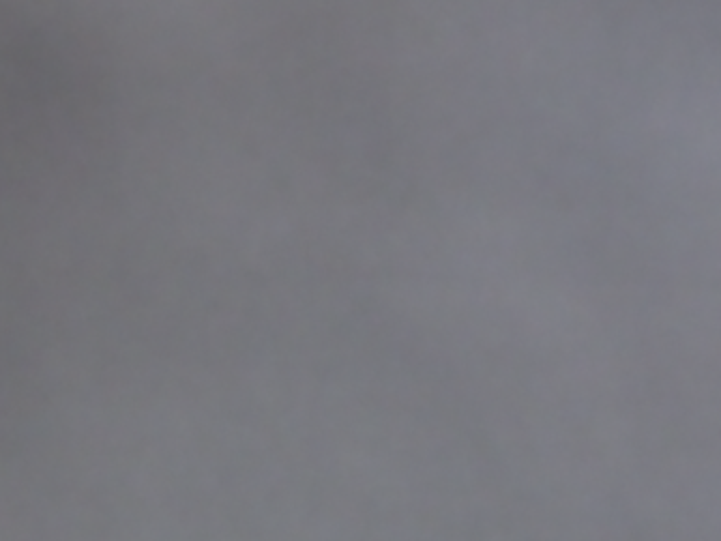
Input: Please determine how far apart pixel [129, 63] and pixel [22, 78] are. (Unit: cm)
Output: 0.5 centimetres
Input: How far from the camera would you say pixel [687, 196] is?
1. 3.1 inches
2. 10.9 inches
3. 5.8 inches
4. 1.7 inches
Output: 1. 3.1 inches
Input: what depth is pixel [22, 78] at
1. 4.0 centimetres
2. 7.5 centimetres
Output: 2. 7.5 centimetres
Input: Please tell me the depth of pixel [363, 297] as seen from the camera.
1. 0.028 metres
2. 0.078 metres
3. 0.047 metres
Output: 2. 0.078 metres
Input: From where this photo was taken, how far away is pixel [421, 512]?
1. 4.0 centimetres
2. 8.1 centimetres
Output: 2. 8.1 centimetres
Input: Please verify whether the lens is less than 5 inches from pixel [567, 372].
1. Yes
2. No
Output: 1. Yes
